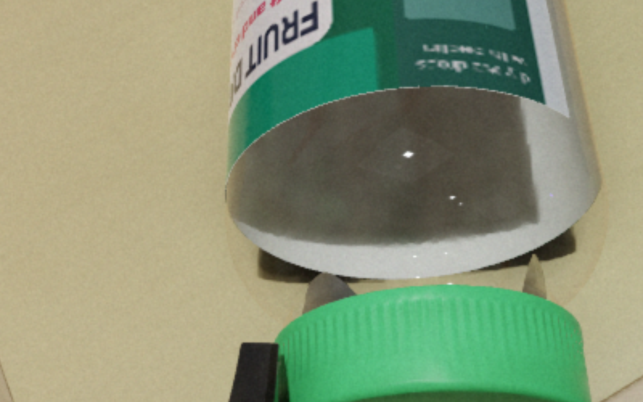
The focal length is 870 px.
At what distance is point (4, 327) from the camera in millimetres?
239

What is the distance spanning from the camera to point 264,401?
133mm

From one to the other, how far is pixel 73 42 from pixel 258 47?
0.131 metres

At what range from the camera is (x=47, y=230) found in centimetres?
25.3

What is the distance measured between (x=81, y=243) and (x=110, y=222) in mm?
10

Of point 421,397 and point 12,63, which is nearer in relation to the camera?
point 421,397

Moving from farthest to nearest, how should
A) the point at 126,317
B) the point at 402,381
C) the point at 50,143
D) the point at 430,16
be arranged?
the point at 50,143 → the point at 126,317 → the point at 430,16 → the point at 402,381

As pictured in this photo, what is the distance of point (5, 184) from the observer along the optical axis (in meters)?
0.264

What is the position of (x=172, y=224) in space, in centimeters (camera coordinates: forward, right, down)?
(24.6, -4.2, 0.7)

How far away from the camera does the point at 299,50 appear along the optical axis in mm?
170

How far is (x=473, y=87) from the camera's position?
0.157 meters

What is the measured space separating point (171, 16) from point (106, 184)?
0.213 ft

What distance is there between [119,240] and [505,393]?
13.7cm

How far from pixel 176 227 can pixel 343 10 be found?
0.100 m

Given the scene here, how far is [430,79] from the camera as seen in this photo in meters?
0.157

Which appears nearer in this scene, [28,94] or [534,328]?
[534,328]

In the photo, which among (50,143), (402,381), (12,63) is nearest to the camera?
(402,381)

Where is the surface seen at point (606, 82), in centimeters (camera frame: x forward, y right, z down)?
(24.4, 7.8, -3.3)

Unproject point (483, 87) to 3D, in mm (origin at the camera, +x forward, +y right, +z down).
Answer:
(157, 29, -20)

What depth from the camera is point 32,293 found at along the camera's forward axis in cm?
24.3

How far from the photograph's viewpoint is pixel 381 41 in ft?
0.532

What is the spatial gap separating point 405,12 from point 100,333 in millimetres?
124

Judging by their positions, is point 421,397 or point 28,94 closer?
point 421,397
